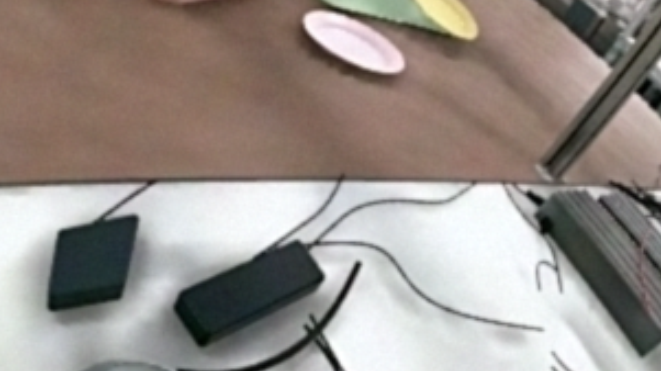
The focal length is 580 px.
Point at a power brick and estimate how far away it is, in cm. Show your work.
Position in the image: (269, 275)
Edges: (236, 265), (262, 317)
Span in the image = sqrt((262 - 236)**2 + (317 - 265)**2) = 58 px
True span ~ 5.0 cm
Depth = focal length * true span / span in the image = 580 * 5.0 / 58 = 50.0 cm
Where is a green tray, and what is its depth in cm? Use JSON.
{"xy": [400, 9], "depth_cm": 121.7}
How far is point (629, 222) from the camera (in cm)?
84.5
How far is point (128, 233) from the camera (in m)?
0.464
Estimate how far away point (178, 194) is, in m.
0.554
